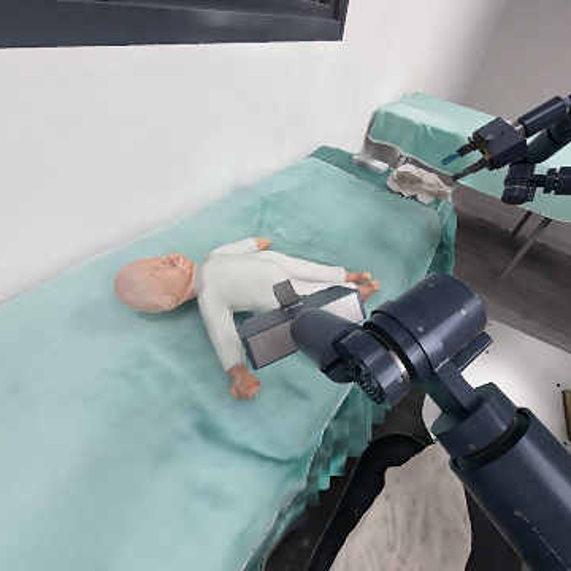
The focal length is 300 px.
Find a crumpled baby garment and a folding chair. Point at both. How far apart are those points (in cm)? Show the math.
Crumpled baby garment: at (425, 181), depth ≈ 112.4 cm
Folding chair: at (349, 514), depth ≈ 61.3 cm
Gap across the image ≈ 91.8 cm
Depth gap = 112.4 - 61.3 = 51.1 cm
Distance = √(gap across the image² + depth gap²) = √(91.8² + 51.1²) = 105.1 cm
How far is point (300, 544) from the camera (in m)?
0.884
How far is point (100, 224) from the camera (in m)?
0.679
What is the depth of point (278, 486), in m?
0.463
